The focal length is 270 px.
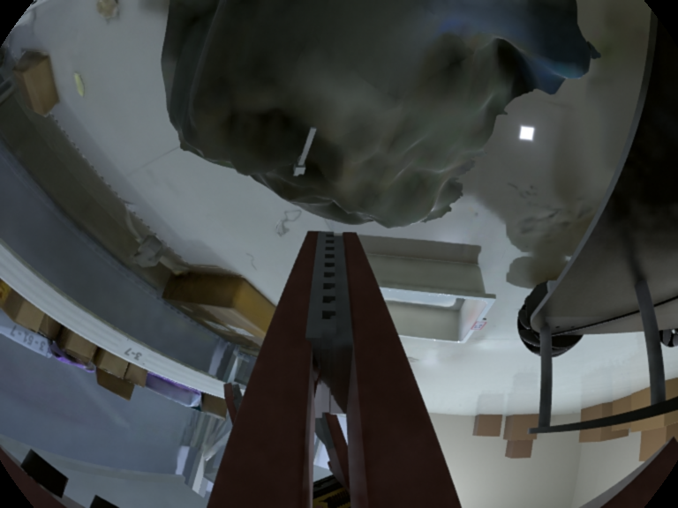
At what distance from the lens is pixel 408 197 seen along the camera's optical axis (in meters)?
0.205

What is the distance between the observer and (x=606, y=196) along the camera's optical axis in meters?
0.150

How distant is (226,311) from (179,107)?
745 mm

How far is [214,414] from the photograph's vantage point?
0.692 metres

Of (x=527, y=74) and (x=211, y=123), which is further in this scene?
(x=527, y=74)

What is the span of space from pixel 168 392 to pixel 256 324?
0.367 m

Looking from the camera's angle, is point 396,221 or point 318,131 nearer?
point 318,131

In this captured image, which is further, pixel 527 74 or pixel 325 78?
pixel 527 74

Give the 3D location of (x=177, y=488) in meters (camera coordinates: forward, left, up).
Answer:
(0.730, 0.704, -1.024)

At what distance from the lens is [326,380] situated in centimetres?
3.8

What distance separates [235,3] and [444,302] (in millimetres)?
669

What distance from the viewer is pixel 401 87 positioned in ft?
0.433

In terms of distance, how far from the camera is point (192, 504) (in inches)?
25.72

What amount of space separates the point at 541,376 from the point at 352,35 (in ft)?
1.553

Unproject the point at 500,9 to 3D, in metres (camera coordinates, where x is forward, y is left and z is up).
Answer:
(0.104, -0.104, 0.159)

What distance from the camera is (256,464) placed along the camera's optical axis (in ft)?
0.059

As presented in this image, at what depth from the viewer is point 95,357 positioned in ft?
1.406
